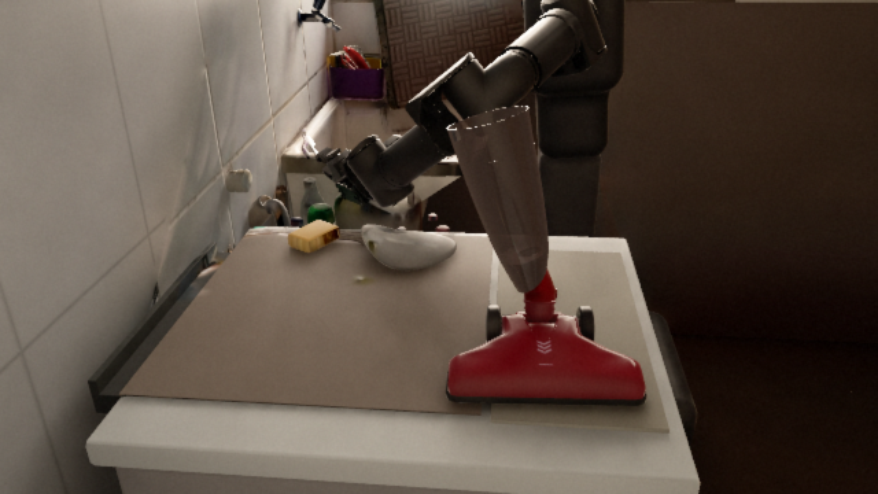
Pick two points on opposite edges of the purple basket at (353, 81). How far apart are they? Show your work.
True size ≈ 15.7 cm
Edge pixels: (330, 83), (385, 79)
Apparent size = √((385 − 330)² + (83 − 79)²) = 55 px
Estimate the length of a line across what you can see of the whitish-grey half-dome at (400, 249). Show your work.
True size ≈ 14.0 cm
Edge pixels: (365, 244), (449, 256)
Apparent size = √((449 − 365)² + (256 − 244)²) = 85 px
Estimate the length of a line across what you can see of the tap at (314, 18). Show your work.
True size ≈ 9.4 cm
Edge pixels: (296, 16), (334, 21)
Apparent size = √((334 − 296)² + (21 − 16)²) = 38 px
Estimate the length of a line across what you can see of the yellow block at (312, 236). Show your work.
True size ≈ 8.4 cm
Edge pixels: (292, 246), (335, 225)
Apparent size = √((335 − 292)² + (246 − 225)²) = 48 px
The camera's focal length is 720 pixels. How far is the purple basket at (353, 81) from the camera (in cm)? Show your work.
Depth = focal length × true size / apparent size = 720 × 15.7 / 55 = 205.5 cm
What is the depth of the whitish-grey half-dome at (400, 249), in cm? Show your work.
Depth = focal length × true size / apparent size = 720 × 14.0 / 85 = 118.6 cm
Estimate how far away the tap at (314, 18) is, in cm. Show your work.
Depth = focal length × true size / apparent size = 720 × 9.4 / 38 = 178.1 cm
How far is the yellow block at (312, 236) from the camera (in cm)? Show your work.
Depth = focal length × true size / apparent size = 720 × 8.4 / 48 = 126.0 cm
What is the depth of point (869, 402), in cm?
212.2
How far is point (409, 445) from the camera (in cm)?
79.2
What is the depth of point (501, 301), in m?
1.05
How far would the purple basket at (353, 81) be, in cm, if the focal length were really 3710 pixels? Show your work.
Depth = focal length × true size / apparent size = 3710 × 15.7 / 55 = 1059.0 cm
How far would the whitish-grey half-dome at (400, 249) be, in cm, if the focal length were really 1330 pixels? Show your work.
Depth = focal length × true size / apparent size = 1330 × 14.0 / 85 = 219.1 cm
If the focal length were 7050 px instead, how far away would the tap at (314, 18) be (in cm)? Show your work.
Depth = focal length × true size / apparent size = 7050 × 9.4 / 38 = 1743.9 cm
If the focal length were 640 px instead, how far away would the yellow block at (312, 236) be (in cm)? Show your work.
Depth = focal length × true size / apparent size = 640 × 8.4 / 48 = 112.0 cm
